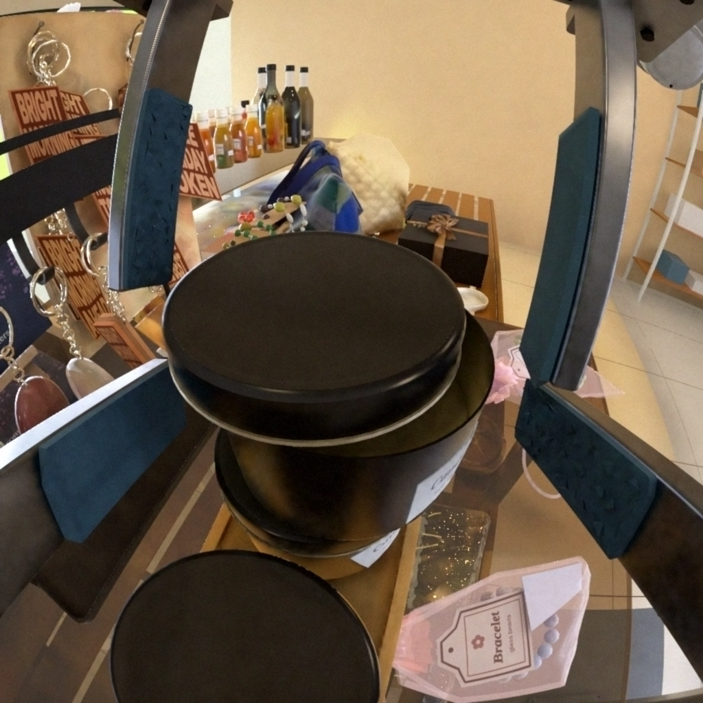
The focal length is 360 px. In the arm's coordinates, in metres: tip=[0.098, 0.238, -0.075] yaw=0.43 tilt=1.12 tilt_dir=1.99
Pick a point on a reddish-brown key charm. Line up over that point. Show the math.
Reddish-brown key charm: pixel (46, 395)
Going straight down, the gripper lands at: (347, 440)
Error right in the picture ≈ -0.139 m
Error up in the picture ≈ 0.015 m
Picture right, in the arm's axes = (cos(yaw), sin(yaw)) = (cos(0.43), sin(0.43)) = (0.909, 0.417)
Picture up, in the arm's axes = (-sin(yaw), cos(yaw)) = (-0.417, 0.909)
Move = error right × picture right + error up × picture up = -0.139 × (0.909, 0.417) + 0.015 × (-0.417, 0.909) = (-0.133, -0.044) m
New position = tip + move = (0.098, 0.238) + (-0.133, -0.044) = (-0.035, 0.194) m
Length of the move = √((-0.133)² + (-0.044)²) = 0.140 m
Lined up before moving (within 0.02 m)? 0.140 ≥ 0.02, so no
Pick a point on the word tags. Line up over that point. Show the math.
Word tags: pixel (36, 112)
Going straight down, the gripper lands at: (347, 440)
Error right in the picture ≈ -0.194 m
Error up in the picture ≈ 0.117 m
Picture right, in the arm's axes = (cos(yaw), sin(yaw)) = (cos(0.43), sin(0.43)) = (0.909, 0.417)
Picture up, in the arm's axes = (-sin(yaw), cos(yaw)) = (-0.417, 0.909)
Move = error right × picture right + error up × picture up = -0.194 × (0.909, 0.417) + 0.117 × (-0.417, 0.909) = (-0.225, 0.025) m
New position = tip + move = (0.098, 0.238) + (-0.225, 0.025) = (-0.127, 0.263) m
Length of the move = √((-0.225)² + 0.025²) = 0.226 m
Lined up before moving (within 0.02 m)? 0.226 ≥ 0.02, so no
